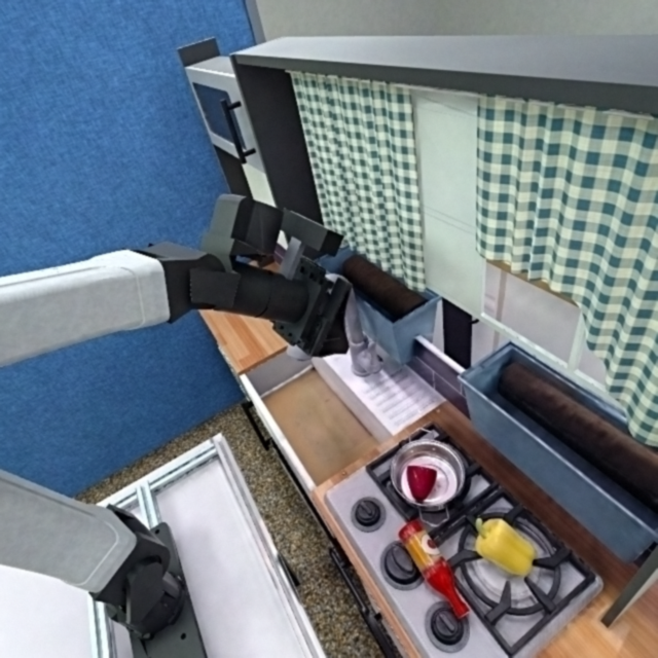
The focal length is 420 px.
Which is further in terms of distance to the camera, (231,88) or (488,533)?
(231,88)

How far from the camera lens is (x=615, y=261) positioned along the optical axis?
1.057 feet

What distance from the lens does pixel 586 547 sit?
519mm

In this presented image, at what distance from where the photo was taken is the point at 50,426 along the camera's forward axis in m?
1.18

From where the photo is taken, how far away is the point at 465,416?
2.262 ft

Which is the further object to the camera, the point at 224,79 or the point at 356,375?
the point at 356,375

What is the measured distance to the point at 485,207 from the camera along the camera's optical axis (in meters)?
0.41

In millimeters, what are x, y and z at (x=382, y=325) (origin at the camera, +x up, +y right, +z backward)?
(6, 89, -694)

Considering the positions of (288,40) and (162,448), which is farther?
(162,448)

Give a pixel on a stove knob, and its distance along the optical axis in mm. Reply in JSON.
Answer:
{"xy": [442, 624], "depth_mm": 469}

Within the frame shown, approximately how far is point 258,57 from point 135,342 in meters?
0.89

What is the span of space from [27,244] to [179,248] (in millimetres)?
767

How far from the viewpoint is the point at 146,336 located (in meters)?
1.20

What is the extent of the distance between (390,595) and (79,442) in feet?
3.62

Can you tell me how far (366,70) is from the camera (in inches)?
14.21

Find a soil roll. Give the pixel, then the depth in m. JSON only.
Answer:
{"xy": [619, 465], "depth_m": 0.445}

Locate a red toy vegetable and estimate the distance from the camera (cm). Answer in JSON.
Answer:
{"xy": [415, 474], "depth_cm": 55.8}

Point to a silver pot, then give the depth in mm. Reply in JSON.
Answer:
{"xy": [425, 448], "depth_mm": 609}

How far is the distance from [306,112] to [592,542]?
2.314 feet

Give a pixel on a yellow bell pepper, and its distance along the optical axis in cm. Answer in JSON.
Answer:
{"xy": [517, 559], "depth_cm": 47.2}

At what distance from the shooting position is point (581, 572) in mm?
488

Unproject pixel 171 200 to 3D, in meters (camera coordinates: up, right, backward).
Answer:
(0.318, -0.392, -1.049)
